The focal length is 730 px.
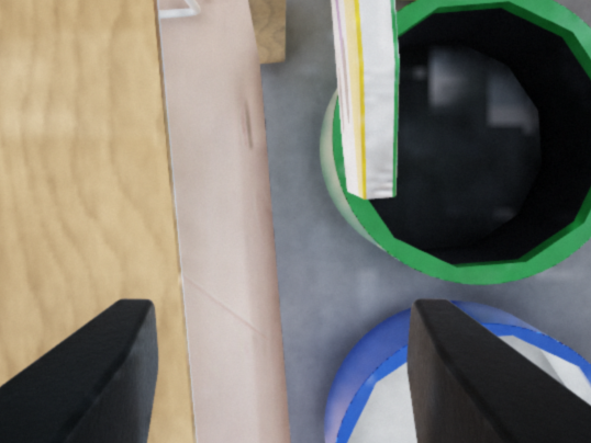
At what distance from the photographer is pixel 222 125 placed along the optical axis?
1.001 feet

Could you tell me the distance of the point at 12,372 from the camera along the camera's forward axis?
0.486ft

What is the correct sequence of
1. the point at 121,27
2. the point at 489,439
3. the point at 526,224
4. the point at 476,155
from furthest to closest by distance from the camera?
the point at 476,155
the point at 526,224
the point at 121,27
the point at 489,439

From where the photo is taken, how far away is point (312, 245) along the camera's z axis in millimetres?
294

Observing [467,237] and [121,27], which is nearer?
[121,27]

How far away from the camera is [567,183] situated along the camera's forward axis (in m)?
0.248

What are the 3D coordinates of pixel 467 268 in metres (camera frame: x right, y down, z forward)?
(0.052, 0.014, 0.221)

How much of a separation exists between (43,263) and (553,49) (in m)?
0.174

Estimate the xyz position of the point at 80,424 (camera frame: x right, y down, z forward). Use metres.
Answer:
(-0.018, 0.017, 0.061)

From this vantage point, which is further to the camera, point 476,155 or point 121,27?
point 476,155

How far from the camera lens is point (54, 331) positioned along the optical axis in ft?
0.485

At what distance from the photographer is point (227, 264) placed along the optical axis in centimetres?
30.8

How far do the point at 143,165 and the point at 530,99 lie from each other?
0.603 feet

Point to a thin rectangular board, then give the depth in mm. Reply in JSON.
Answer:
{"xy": [359, 10], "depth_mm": 89}

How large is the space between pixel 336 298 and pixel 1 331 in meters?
0.167

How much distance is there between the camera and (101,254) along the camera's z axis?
14.7 cm

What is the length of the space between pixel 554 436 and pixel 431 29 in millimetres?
209

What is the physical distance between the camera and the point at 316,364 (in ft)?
0.972
